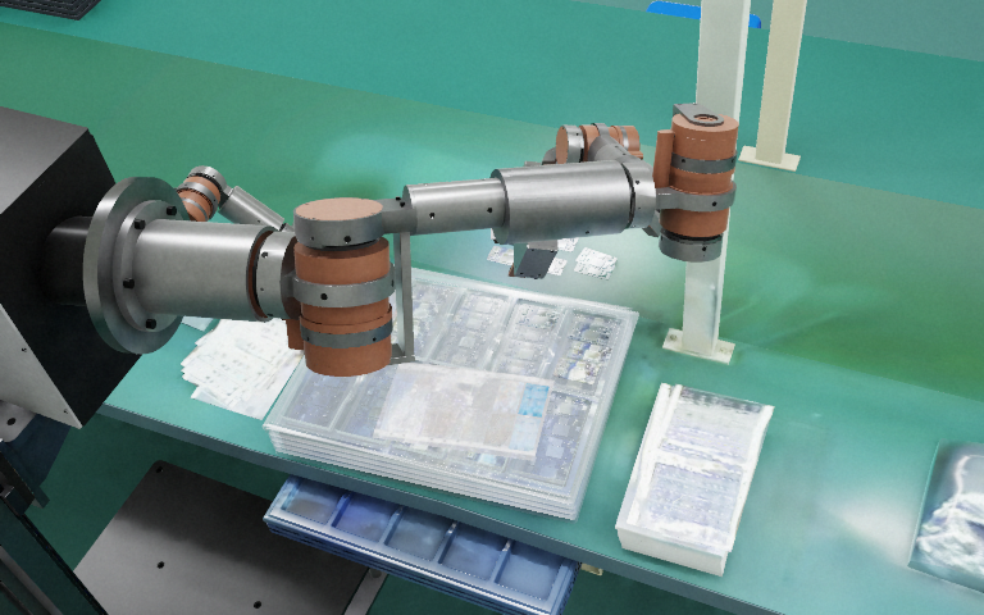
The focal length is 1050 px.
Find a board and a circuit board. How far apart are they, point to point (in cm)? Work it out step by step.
Board: at (591, 370), depth ~ 149.8 cm
Circuit board: at (534, 314), depth ~ 157.9 cm
Offset in the image plane ~ 11.1 cm
Depth offset = 157.9 - 149.8 = 8.1 cm
Total distance = sqrt(offset in the image plane**2 + depth offset**2) = sqrt(11.1**2 + 8.1**2) = 13.7 cm
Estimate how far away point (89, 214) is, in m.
1.070
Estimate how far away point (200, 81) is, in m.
2.184
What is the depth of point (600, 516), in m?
1.424
